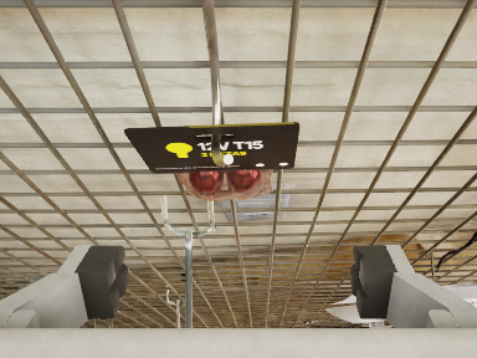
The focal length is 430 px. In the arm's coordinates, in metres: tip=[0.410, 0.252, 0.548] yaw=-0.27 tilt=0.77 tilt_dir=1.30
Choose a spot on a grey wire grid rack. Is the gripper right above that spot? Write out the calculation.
Grey wire grid rack: at (393, 4)
Going straight down, the gripper lands at: (254, 310)
Offset right in the picture ≈ 0.044 m
Offset up in the picture ≈ 0.063 m
Picture right, in the arm's axes = (cos(yaw), sin(yaw)) = (cos(-0.27), sin(-0.27)) = (0.964, -0.267)
Picture up, in the arm's axes = (-sin(yaw), cos(yaw)) = (0.267, 0.964)
Move = offset right · picture right + offset up · picture up = 0.044 · (0.964, -0.267) + 0.063 · (0.267, 0.964) = (0.059, 0.049) m
Goal = tip + move = (0.410, 0.252) + (0.059, 0.049) = (0.469, 0.301) m
Length of the move = √(0.059² + 0.049²) = 0.077 m
Lined up (within 0.02 m)? 0.077 ≥ 0.02, so no
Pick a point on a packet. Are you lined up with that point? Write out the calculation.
Packet: at (250, 144)
Going straight down, the gripper lands at: (254, 310)
Offset right in the picture ≈ 0.004 m
Offset up in the picture ≈ 0.039 m
Picture right, in the arm's axes = (cos(yaw), sin(yaw)) = (cos(-0.27), sin(-0.27)) = (0.964, -0.267)
Picture up, in the arm's axes = (-sin(yaw), cos(yaw)) = (0.267, 0.964)
Move = offset right · picture right + offset up · picture up = 0.004 · (0.964, -0.267) + 0.039 · (0.267, 0.964) = (0.014, 0.037) m
Goal = tip + move = (0.410, 0.252) + (0.014, 0.037) = (0.424, 0.289) m
Length of the move = √(0.014² + 0.037²) = 0.040 m
Lined up (within 0.02 m)? 0.040 ≥ 0.02, so no
